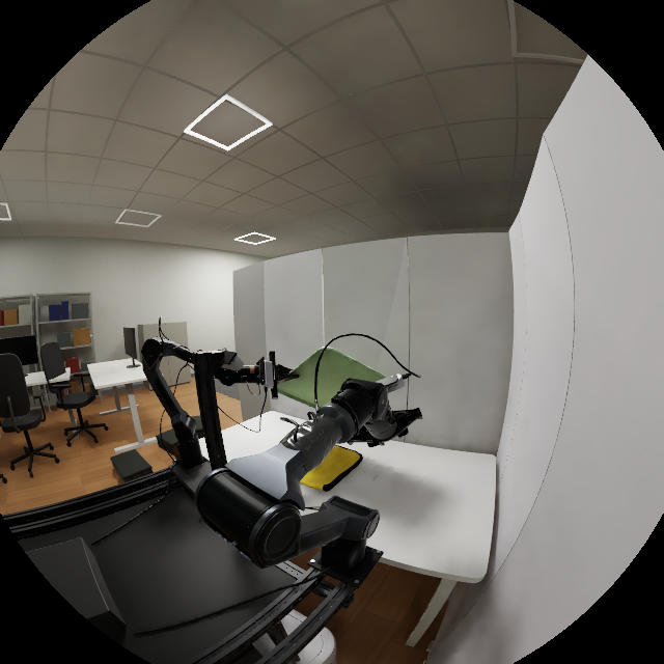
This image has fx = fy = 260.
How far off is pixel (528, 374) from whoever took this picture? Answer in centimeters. approximately 54.3 cm
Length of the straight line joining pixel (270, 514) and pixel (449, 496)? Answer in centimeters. approximately 71.0 cm
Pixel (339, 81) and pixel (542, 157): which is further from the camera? pixel (339, 81)
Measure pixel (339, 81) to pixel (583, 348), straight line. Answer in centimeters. approximately 187.0 cm
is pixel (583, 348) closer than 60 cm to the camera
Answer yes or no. yes
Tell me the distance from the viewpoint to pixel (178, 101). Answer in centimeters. approximately 105.0 cm
